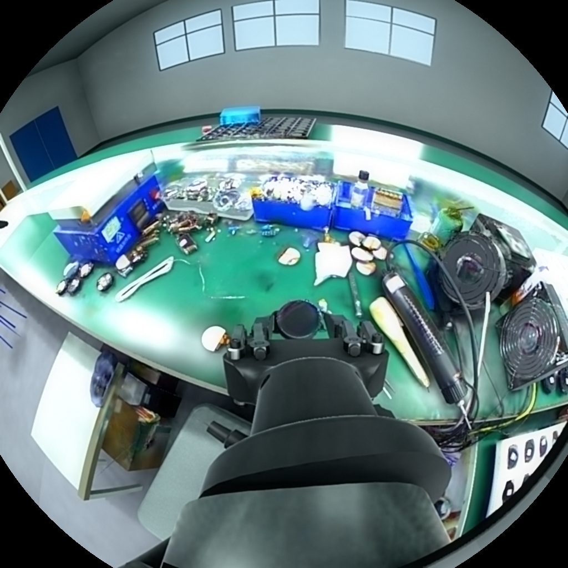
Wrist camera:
distance from the cooling fan at (533, 338) to the blue parts bin at (289, 216)?
My estimate is 45.8 cm.

What's the as-the-crow-flies distance from point (258, 215) to the hot plate at (98, 216)?
Around 31.5 cm, point to point.

Which object, the hot plate at (98, 216) or the black electric screwdriver at (447, 384), has more distance to the camera?
the hot plate

Which object has the greater depth, the cooling fan at (533, 338) or the blue parts bin at (289, 216)?
the blue parts bin

Distance from camera to point (399, 430): does it exceed 8 cm?
no

Is the distance from the camera to point (236, 480) smaller than the distance from the camera to point (465, 457)?
yes

Between point (45, 228) and point (192, 257), what's closest to the camera?
Point (192, 257) is nearer.

